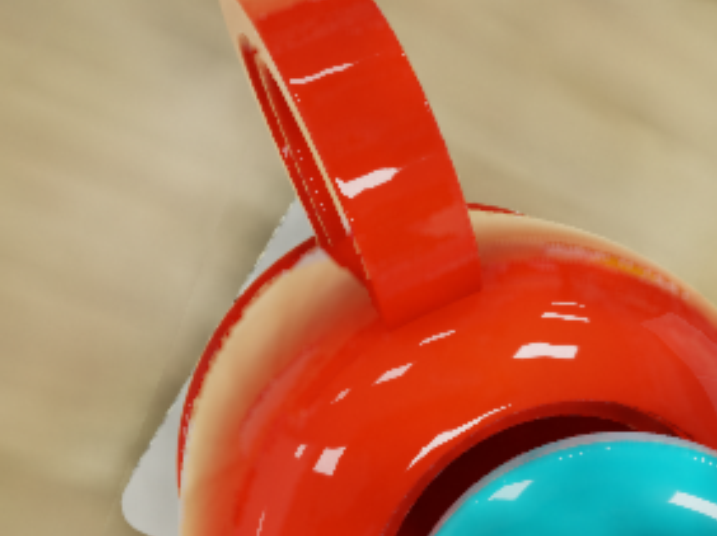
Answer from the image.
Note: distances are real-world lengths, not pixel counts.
From pixel (565, 24) to pixel (108, 52) it is 10 cm.
Looking through the camera, pixel (108, 52) is about 19 cm away.
In the real scene, pixel (314, 171) and pixel (166, 107) are separated by 6 cm, point to point.
The range from the camera to pixel (565, 24) is 20 cm.
From where the picture was taken, pixel (29, 450) is about 19 cm away.
